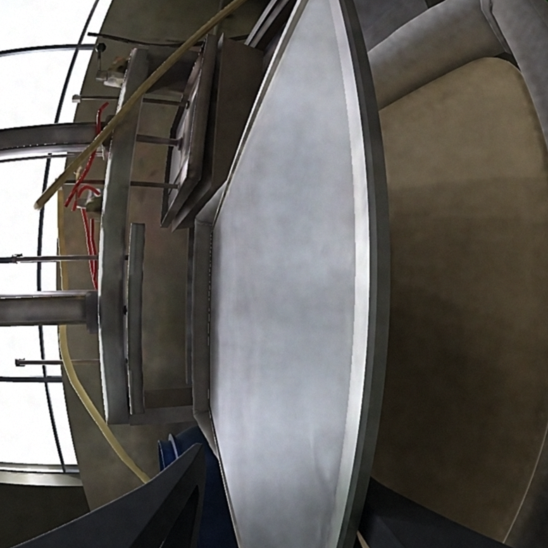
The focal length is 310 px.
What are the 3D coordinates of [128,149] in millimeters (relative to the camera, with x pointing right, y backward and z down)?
(-318, -601, -291)

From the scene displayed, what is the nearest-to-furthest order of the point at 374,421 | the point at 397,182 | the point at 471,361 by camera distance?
the point at 374,421 < the point at 471,361 < the point at 397,182

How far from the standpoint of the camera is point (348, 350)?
0.206 ft

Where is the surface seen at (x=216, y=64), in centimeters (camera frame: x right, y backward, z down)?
(-10.7, -52.5, -43.5)

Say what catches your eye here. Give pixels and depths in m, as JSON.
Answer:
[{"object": "steel press beam", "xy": [112, 257], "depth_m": 0.585}, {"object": "yellow hose", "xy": [233, 6], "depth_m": 0.470}, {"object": "steel press plate", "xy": [174, 193], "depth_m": 0.768}, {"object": "flat metal plate", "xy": [316, 120], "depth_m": 0.085}]

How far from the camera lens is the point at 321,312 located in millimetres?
78

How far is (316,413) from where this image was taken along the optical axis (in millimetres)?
75

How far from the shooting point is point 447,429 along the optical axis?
0.388 ft

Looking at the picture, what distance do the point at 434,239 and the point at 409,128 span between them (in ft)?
0.222

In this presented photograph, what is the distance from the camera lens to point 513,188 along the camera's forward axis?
100mm

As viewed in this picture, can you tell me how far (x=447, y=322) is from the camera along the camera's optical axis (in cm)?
12.9

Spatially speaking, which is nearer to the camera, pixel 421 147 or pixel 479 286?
pixel 479 286

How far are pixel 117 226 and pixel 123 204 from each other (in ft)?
0.166

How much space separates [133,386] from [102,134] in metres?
0.523

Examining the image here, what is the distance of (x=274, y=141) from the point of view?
0.132 m

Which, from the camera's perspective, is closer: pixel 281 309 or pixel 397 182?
pixel 281 309

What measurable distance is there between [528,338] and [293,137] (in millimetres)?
119

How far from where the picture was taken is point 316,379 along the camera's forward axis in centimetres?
7.8
